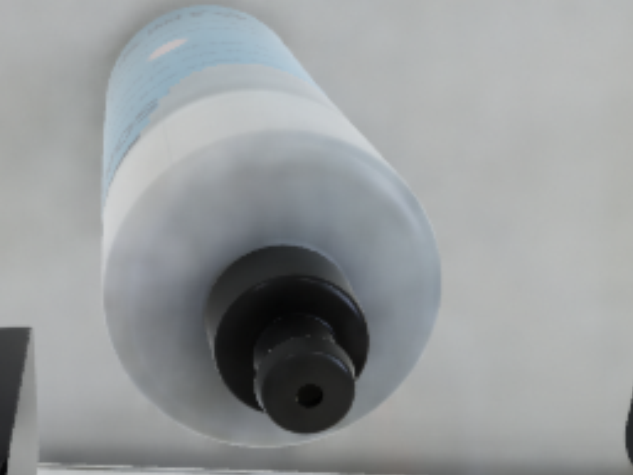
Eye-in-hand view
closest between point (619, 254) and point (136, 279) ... Point (136, 279)
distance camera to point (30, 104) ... 35.4 centimetres
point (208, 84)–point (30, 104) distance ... 13.7 centimetres
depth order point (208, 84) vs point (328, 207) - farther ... Point (208, 84)
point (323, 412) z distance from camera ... 16.7 centimetres
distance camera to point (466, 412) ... 41.8 centimetres
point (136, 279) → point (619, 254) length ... 25.3 centimetres
